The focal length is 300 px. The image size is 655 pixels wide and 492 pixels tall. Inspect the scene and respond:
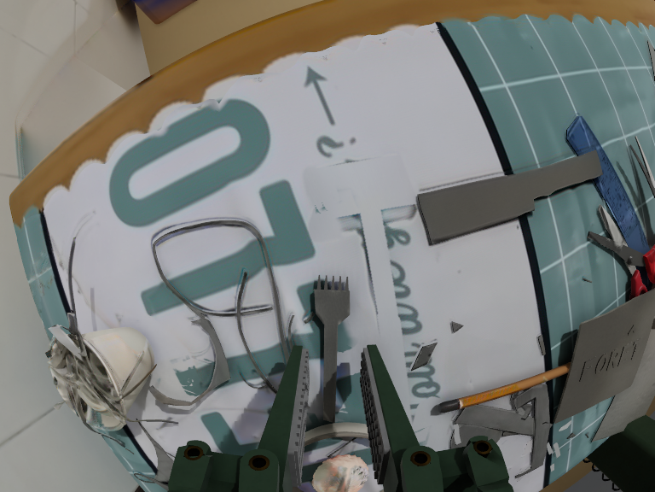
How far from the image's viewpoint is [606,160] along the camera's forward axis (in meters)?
0.156

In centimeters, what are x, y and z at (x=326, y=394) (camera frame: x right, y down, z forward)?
(-0.1, 8.7, 16.3)

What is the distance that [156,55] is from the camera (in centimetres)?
93.4

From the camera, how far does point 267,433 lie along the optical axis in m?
0.085

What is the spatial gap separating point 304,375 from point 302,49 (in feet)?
0.577

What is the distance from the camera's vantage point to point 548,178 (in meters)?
0.156

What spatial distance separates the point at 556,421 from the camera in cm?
16.5

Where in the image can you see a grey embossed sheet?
(596, 369)

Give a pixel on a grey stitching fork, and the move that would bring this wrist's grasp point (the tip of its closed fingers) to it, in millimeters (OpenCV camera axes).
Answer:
(332, 301), offset (-1, -32, 15)

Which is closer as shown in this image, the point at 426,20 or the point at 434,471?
the point at 434,471

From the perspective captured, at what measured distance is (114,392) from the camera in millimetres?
120

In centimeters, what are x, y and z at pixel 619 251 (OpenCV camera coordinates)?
(22.9, 0.4, 15.8)

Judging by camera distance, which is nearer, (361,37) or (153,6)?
(361,37)

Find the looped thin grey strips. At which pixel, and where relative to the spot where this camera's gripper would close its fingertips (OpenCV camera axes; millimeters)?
(204, 224), offset (-72, -74, 15)

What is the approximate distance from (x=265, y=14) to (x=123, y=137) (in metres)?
1.139

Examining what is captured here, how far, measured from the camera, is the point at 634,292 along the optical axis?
157 millimetres

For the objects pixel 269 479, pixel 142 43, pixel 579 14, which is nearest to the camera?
pixel 269 479

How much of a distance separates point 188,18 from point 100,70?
0.581 m

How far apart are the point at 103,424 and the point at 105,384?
2.9 centimetres

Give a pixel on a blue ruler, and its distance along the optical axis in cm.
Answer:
[625,214], 15.9 cm

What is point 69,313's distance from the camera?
0.346 ft

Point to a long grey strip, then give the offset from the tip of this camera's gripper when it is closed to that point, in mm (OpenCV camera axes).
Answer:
(459, 204), offset (71, -85, 15)

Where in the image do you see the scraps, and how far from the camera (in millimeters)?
(106, 401), 114 millimeters
